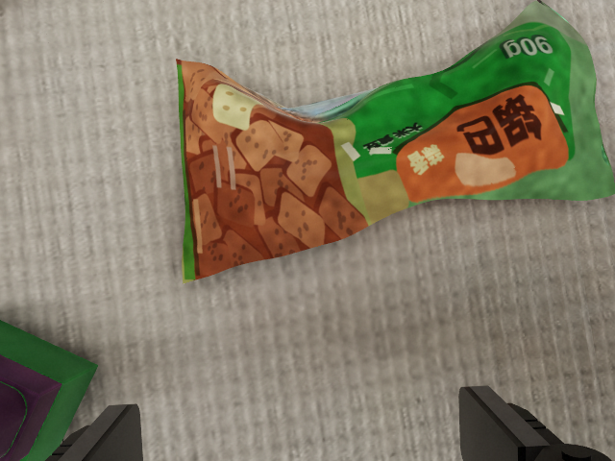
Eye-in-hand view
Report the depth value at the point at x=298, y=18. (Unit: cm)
26.2 centimeters
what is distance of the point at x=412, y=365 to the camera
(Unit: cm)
25.3 centimeters
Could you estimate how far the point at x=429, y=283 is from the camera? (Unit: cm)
25.5 centimeters
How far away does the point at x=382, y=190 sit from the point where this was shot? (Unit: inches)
8.4 inches
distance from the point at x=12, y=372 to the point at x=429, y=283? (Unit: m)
0.185 meters
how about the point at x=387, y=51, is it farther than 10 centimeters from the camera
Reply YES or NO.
YES
